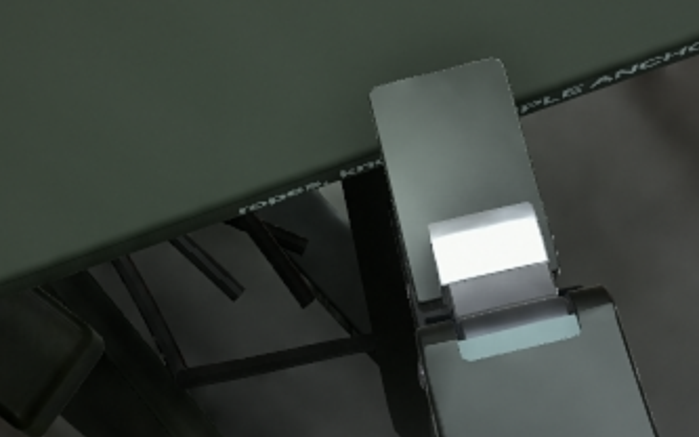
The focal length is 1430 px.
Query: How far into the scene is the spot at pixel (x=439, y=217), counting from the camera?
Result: 22.2 cm
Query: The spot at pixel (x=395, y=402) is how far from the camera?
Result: 103.2 cm
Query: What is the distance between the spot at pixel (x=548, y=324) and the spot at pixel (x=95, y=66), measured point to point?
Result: 11.3 cm
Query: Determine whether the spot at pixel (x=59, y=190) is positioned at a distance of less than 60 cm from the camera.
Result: yes
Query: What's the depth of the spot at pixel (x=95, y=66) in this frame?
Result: 26.5 cm
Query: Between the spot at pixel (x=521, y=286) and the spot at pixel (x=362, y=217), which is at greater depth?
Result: the spot at pixel (x=362, y=217)
